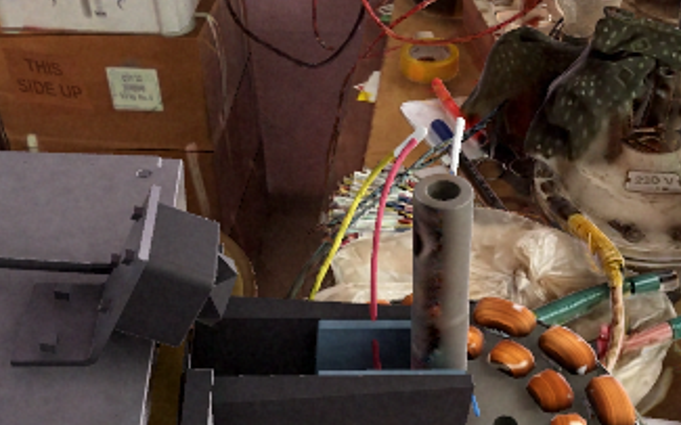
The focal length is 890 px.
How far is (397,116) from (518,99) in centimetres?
12.6

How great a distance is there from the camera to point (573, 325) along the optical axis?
0.530 metres

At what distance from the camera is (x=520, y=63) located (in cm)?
67.7

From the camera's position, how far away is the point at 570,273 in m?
0.558

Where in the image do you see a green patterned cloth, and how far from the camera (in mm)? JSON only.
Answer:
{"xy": [604, 95], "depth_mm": 575}

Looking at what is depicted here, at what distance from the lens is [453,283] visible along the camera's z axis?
8.39 inches

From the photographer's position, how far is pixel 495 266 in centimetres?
56.5

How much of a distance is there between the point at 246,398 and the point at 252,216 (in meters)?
1.543

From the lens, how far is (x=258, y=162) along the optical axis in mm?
1795

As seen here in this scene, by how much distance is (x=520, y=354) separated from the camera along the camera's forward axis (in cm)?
27.6

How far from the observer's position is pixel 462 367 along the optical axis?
23.4 centimetres

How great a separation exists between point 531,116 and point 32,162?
0.488m

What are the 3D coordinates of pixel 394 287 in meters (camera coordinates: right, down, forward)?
(0.034, 0.047, 0.551)

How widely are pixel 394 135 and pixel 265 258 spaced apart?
1.064 m

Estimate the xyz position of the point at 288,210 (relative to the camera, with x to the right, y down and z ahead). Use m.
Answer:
(-0.108, -0.003, 1.916)
